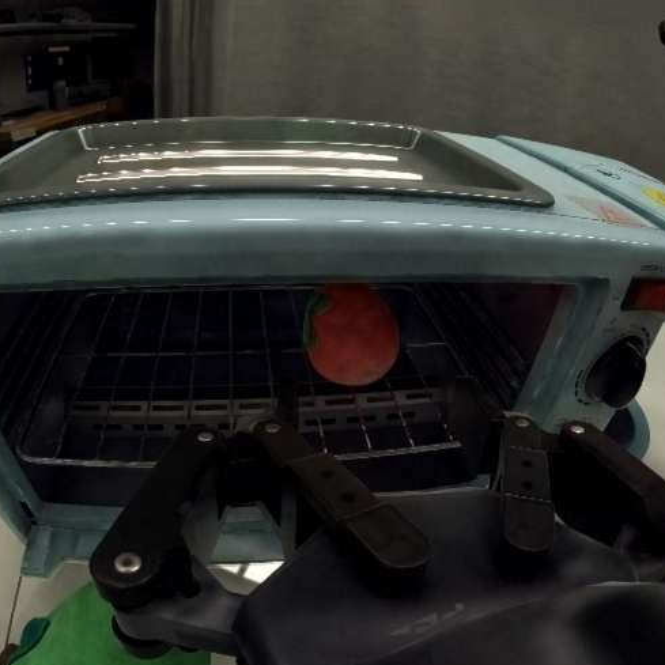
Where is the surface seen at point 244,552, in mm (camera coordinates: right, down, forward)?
(-40, 106, 192)

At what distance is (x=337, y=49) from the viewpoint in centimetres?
84.8

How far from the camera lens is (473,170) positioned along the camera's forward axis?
192 millimetres

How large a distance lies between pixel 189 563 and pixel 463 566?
0.051 m

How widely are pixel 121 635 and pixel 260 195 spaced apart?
119mm

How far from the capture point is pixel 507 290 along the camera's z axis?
0.206 m

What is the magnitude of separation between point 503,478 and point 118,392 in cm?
22.8

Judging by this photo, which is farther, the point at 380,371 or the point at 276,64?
the point at 276,64

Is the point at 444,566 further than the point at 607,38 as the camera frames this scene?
No

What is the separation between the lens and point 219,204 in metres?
0.115

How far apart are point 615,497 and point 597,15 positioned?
38.66 inches

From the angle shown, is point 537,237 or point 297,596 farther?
point 537,237

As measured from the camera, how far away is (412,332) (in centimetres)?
33.0

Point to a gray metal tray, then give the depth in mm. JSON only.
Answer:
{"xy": [263, 140], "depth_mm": 235}

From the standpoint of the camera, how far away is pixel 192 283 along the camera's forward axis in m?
0.122

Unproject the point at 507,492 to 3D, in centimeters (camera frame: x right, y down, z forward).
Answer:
(3.9, 3.5, 8.9)

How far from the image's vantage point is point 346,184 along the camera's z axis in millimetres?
130

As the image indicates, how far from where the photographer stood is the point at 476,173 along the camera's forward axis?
19.0cm
